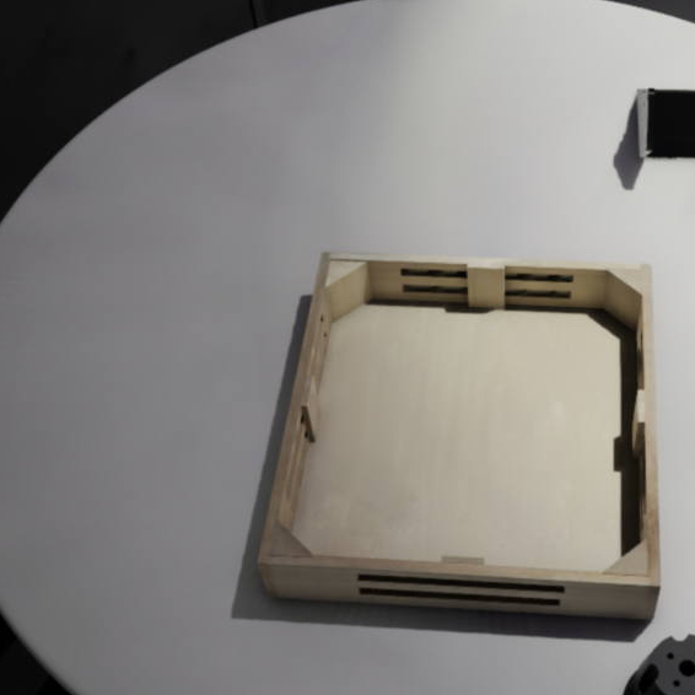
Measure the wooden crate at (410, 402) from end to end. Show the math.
True size ≈ 28.1 cm
Opposite edges: (286, 420), (656, 442)
Size in pixels = √((656 − 286)² + (442 − 420)²) = 371 px
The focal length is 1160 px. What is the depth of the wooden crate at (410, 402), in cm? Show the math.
Distance from the camera = focal length × true size / size in pixels = 1160 × 28.1 / 371 = 87.9 cm
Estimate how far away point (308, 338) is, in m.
0.939
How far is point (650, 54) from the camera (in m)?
1.232
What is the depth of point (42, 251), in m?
1.078
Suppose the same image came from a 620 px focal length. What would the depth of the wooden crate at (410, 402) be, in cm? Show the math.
Distance from the camera = focal length × true size / size in pixels = 620 × 28.1 / 371 = 47.0 cm
